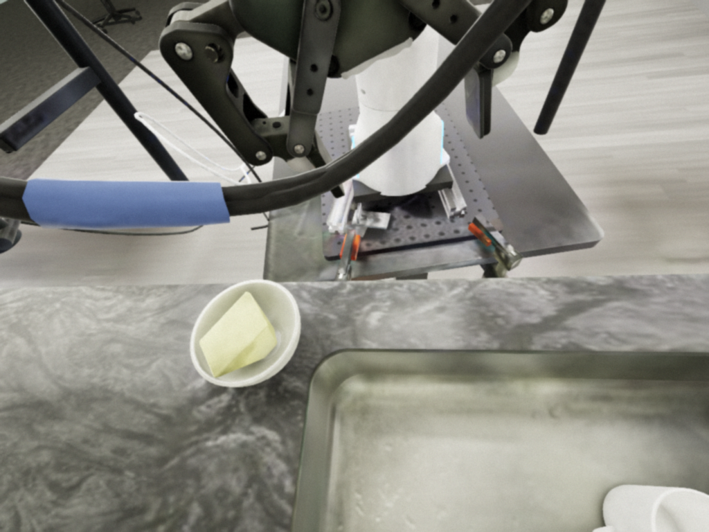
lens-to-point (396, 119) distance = 69 millimetres
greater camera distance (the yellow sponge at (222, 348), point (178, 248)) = point (178, 248)
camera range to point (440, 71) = 61 millimetres
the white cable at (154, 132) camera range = 405 millimetres
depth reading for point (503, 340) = 316 millimetres
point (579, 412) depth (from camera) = 391 millimetres
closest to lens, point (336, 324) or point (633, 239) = point (336, 324)
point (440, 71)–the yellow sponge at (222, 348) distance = 299 millimetres
